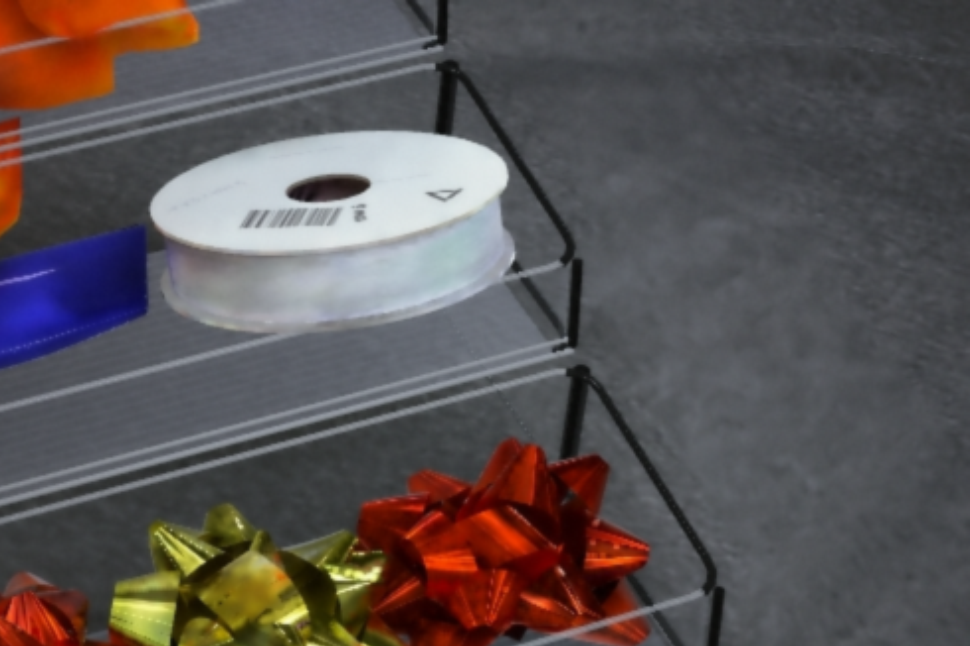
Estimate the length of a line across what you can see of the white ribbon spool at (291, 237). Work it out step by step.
True span: about 7.6 cm
Edge pixels: (166, 255), (500, 209)
Span in the image = sqrt((500 - 166)^2 + (255 - 209)^2) = 337 px
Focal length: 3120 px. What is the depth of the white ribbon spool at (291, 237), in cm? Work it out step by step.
Depth = focal length * true span / span in the image = 3120 * 7.6 / 337 = 70.4 cm
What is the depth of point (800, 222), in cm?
83.1
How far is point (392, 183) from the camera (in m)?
0.711
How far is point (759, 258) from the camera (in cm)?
82.0
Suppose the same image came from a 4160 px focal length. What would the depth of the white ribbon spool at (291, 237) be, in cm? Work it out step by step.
Depth = focal length * true span / span in the image = 4160 * 7.6 / 337 = 93.8 cm
